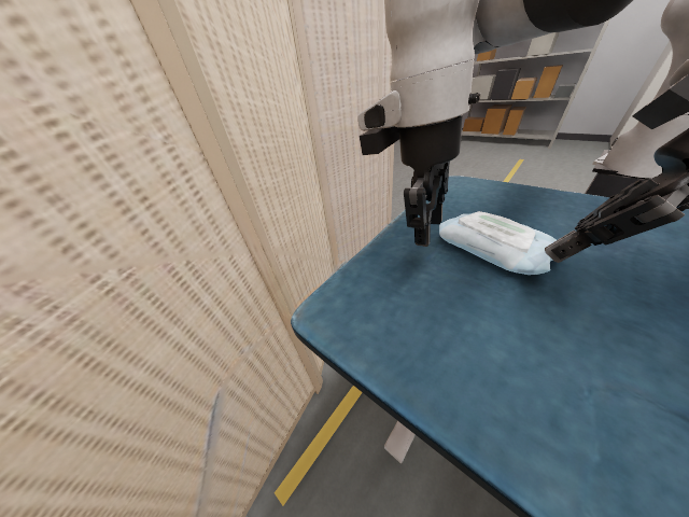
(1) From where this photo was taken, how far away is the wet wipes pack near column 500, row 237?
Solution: about 15 inches
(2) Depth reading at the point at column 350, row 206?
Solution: about 43 inches
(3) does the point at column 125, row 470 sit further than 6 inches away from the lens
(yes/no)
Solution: yes
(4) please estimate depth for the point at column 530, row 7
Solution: about 7 inches
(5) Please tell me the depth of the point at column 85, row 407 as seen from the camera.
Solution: about 11 inches
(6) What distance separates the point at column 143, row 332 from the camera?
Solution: about 12 inches
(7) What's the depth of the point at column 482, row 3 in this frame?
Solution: about 9 inches
